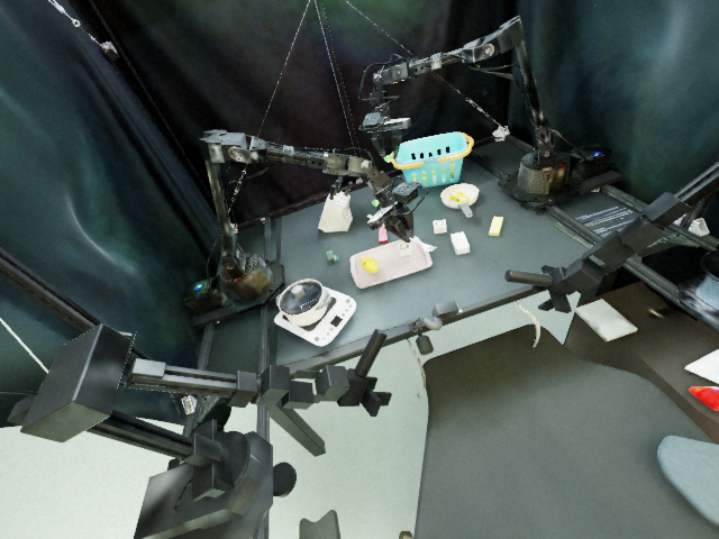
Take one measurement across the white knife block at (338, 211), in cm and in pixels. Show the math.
Physical size: about 13.4 cm
Opposite edges: (333, 231), (343, 193)
Size in the image = sqrt((343 - 333)^2 + (231 - 193)^2) = 39 px
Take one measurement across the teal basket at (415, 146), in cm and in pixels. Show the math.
Physical size: about 23.4 cm
Opposite edges: (395, 167), (466, 155)
Size in the image = sqrt((466 - 395)^2 + (167 - 155)^2) = 72 px
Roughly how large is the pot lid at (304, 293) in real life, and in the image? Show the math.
Physical size: about 10.7 cm
Opposite edges: (286, 313), (316, 282)
Size in the image = sqrt((316 - 286)^2 + (313 - 282)^2) = 43 px
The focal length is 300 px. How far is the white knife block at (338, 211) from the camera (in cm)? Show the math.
Depth = focal length * physical size / size in the image = 300 * 13.4 / 39 = 103.1 cm
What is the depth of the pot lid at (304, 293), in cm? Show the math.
Depth = focal length * physical size / size in the image = 300 * 10.7 / 43 = 74.7 cm
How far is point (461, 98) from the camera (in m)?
1.151
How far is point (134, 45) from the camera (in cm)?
86.4
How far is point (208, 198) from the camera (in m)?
1.154
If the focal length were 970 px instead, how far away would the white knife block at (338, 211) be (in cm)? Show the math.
Depth = focal length * physical size / size in the image = 970 * 13.4 / 39 = 333.3 cm
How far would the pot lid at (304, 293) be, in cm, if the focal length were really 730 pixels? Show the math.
Depth = focal length * physical size / size in the image = 730 * 10.7 / 43 = 181.7 cm
